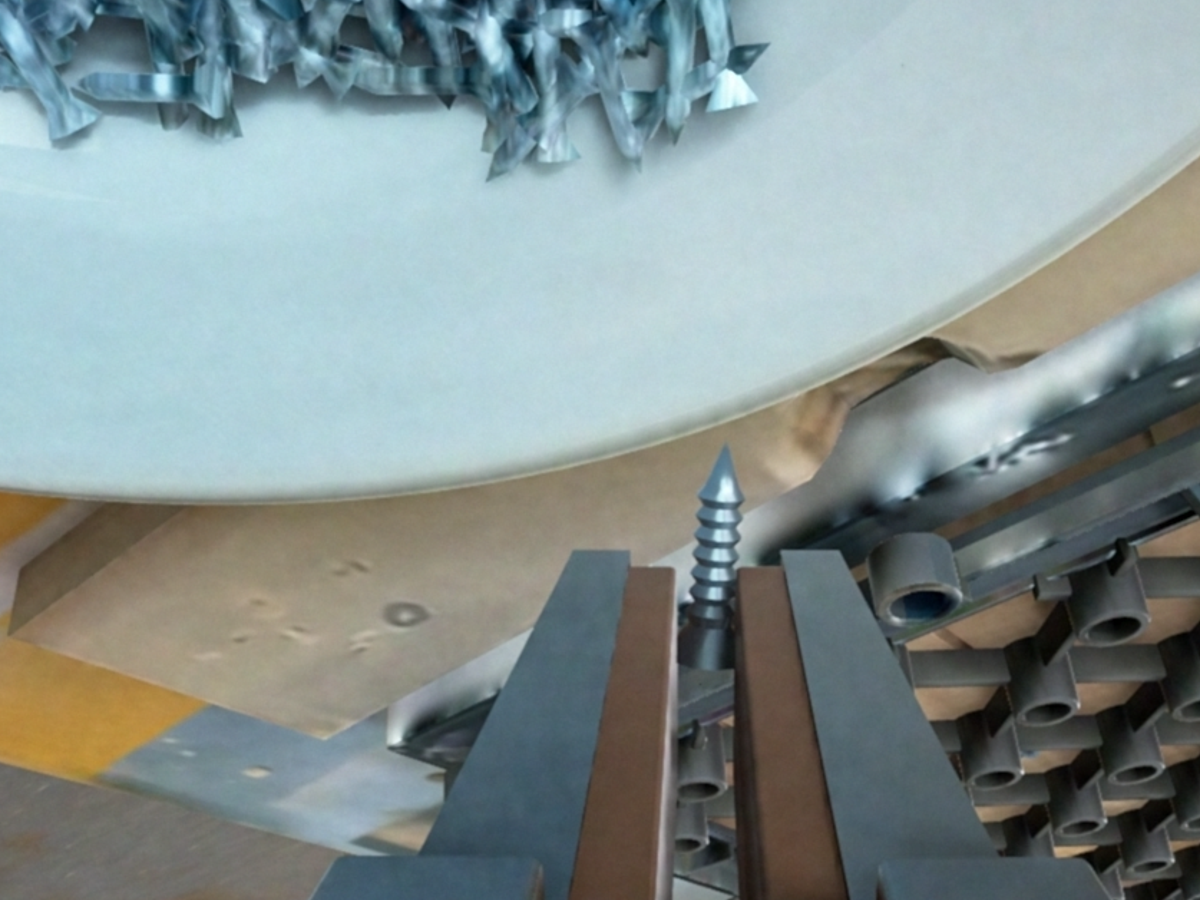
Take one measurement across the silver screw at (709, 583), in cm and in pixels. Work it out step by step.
Physical span ≈ 1.3 cm
Endpoints: (705, 669), (717, 458)
Apparent span = √((717 − 705)² + (669 − 458)²) = 211 px
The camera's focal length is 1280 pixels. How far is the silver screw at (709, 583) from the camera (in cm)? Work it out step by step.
Depth = focal length × physical span / apparent span = 1280 × 1.3 / 211 = 7.9 cm
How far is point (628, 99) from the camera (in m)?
0.116
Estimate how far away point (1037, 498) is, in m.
0.192
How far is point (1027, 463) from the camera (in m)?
0.188
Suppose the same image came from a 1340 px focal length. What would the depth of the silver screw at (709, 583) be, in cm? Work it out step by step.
Depth = focal length × physical span / apparent span = 1340 × 1.3 / 211 = 8.3 cm
